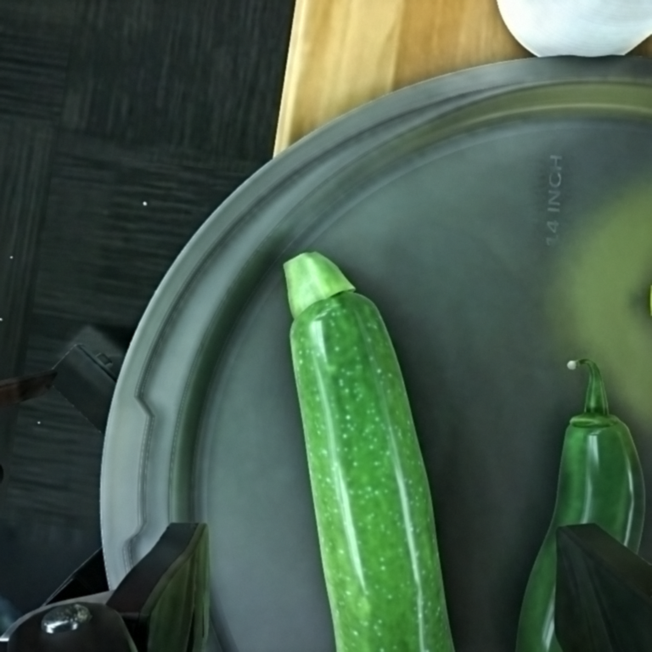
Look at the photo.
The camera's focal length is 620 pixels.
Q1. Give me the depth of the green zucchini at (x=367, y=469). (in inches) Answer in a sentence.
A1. The range from the camera to the green zucchini at (x=367, y=469) is 7.7 inches.

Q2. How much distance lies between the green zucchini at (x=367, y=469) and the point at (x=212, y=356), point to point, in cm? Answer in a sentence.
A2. The estimated distance from the point at (x=212, y=356) to the green zucchini at (x=367, y=469) is 7.6 centimeters.

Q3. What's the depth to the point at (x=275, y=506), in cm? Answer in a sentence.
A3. In this image, the depth of the point at (x=275, y=506) is roughly 23.6 centimeters.

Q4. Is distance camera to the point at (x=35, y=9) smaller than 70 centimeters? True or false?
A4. False

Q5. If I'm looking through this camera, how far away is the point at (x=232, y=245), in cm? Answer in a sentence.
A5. Seen from the camera, the point at (x=232, y=245) lies at a depth of 23.0 centimeters.

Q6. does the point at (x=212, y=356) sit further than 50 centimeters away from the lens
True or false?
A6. False

